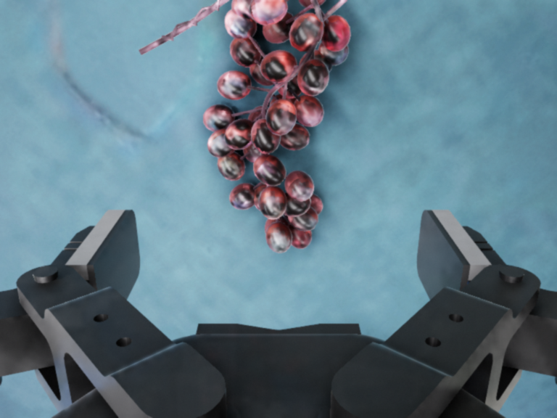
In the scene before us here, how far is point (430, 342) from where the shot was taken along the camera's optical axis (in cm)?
8.8

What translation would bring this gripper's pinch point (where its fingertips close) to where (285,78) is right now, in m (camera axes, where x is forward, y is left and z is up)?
(0.104, -0.003, 0.073)

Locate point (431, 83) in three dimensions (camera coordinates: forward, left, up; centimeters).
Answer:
(30.6, -8.8, 7.2)

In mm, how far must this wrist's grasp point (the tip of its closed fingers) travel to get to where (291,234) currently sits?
154

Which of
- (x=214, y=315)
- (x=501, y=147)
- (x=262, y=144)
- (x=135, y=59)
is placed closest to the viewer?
(x=262, y=144)

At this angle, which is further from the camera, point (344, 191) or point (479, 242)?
point (344, 191)

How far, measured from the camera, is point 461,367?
8.0cm

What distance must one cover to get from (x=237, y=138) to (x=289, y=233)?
66mm

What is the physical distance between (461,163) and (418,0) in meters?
0.100

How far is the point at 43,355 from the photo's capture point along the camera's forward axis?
11.6 cm

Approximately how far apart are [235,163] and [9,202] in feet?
0.485

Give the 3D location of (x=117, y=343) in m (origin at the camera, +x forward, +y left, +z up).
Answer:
(0.086, 0.026, -0.022)

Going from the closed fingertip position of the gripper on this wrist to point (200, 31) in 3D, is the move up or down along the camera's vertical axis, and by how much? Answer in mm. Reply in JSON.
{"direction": "up", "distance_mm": 105}

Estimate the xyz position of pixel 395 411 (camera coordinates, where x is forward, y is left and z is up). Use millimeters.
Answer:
(68, -15, -26)

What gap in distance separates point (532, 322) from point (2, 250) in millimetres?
332

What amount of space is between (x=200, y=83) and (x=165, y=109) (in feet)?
0.085

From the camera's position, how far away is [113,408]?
0.078 m

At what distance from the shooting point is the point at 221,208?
1.104 feet

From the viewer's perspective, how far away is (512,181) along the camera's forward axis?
12.99 inches

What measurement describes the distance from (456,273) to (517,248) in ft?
0.815

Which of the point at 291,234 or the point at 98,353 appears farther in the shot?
the point at 291,234

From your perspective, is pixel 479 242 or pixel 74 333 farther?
pixel 479 242

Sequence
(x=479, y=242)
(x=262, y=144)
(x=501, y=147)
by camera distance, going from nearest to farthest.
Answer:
(x=479, y=242), (x=262, y=144), (x=501, y=147)

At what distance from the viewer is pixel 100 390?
82 mm

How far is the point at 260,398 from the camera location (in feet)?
0.271

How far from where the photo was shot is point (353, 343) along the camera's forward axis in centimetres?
9.5

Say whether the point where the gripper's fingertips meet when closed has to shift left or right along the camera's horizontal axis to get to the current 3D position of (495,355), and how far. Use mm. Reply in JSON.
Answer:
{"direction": "right", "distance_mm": 39}
